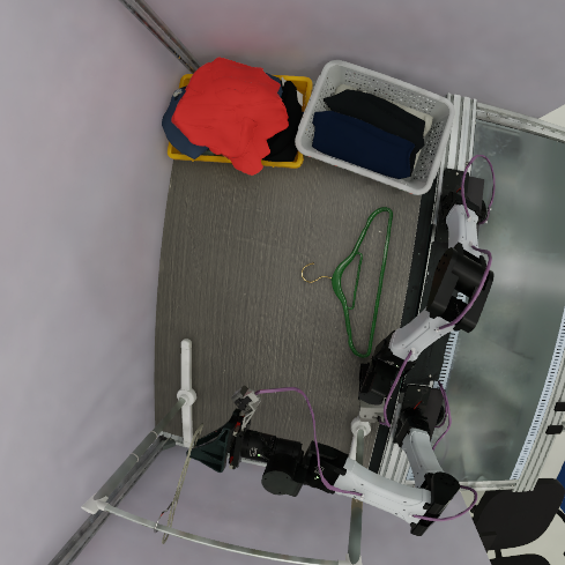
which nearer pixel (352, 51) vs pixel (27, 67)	pixel (27, 67)
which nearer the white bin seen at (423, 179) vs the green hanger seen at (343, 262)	the white bin
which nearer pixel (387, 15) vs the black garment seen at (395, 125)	pixel (387, 15)
